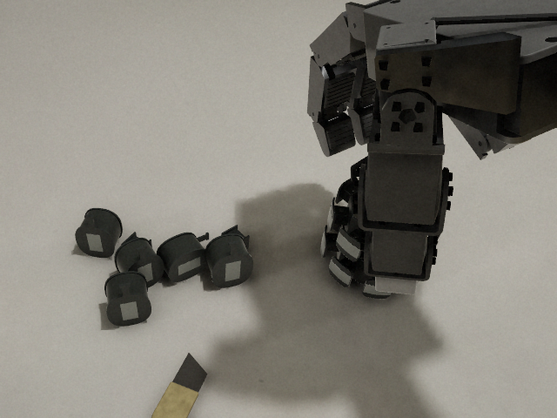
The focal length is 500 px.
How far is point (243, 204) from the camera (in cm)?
44.2
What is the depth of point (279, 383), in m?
0.323
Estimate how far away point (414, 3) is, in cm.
23.7
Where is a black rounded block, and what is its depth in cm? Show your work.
Pixel: (183, 263)
Opposite edges: (177, 234), (197, 273)
Apparent span = sqrt((197 - 177)^2 + (273 - 234)^2) = 44 px
Actual span ≈ 3.4 cm
Depth = focal length * actual span / apparent span = 500 * 3.4 / 44 = 38.6 cm
